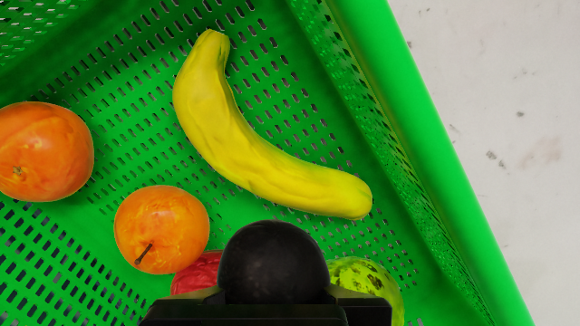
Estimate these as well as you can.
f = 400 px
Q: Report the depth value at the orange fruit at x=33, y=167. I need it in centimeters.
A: 20.8 centimeters from the camera.
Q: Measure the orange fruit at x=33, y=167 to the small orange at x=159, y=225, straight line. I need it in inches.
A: Approximately 2.9 inches.
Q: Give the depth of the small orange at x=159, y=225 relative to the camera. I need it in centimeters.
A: Close to 23.9 centimeters.
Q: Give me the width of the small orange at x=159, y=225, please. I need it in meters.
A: Something like 0.059 meters.
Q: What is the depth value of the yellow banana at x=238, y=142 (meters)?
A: 0.215 meters, roughly.
